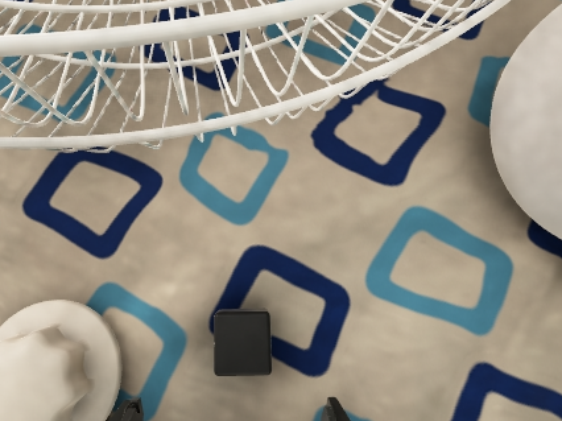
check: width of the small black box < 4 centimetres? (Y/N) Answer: Y
